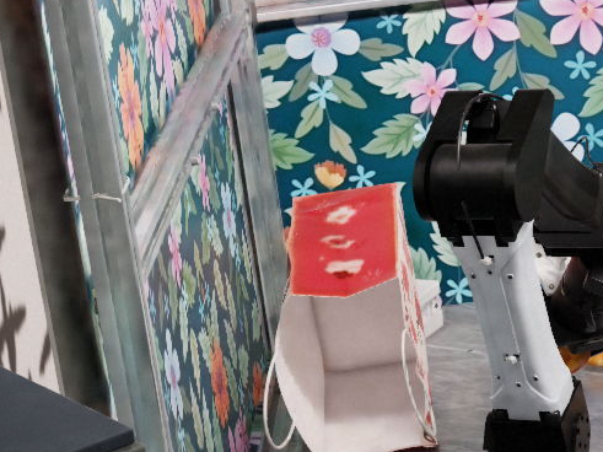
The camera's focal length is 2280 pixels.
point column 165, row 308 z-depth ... 2.16 meters.
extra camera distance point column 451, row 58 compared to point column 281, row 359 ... 0.37 meters.
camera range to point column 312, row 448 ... 2.33 meters.
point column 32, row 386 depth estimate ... 1.60 meters.
